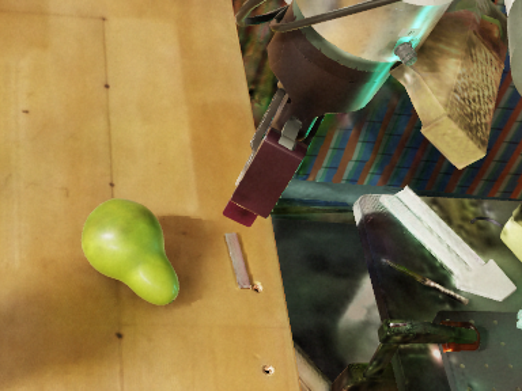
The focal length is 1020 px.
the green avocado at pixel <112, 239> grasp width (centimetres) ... 6
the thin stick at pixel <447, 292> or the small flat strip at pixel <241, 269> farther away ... thin stick
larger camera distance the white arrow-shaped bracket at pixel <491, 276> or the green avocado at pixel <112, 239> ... white arrow-shaped bracket
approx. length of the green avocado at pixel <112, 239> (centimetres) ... 8
